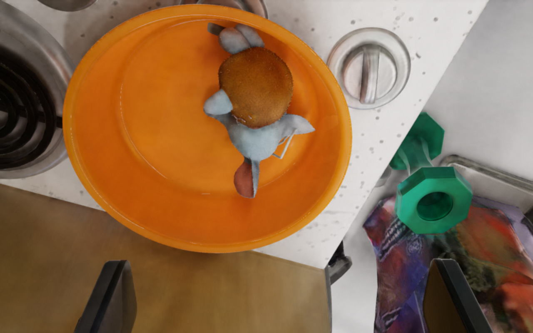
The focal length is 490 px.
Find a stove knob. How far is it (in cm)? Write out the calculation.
Position in the image: (368, 78)
Endpoints: (348, 93), (390, 52)
Span in pixels = √((390 - 348)² + (93 - 52)²) = 59 px
Physical span ≈ 3.4 cm
Depth = focal length × physical span / span in pixels = 490 × 3.4 / 59 = 28.2 cm
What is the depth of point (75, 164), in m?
0.282
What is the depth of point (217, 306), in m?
0.352
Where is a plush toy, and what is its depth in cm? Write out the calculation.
Position in the image: (245, 97)
Endpoints: (222, 29), (274, 156)
Span in pixels = √((274 - 222)² + (156 - 29)²) = 137 px
Physical span ≈ 7.6 cm
Depth = focal length × physical span / span in pixels = 490 × 7.6 / 137 = 27.2 cm
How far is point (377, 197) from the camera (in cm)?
109.7
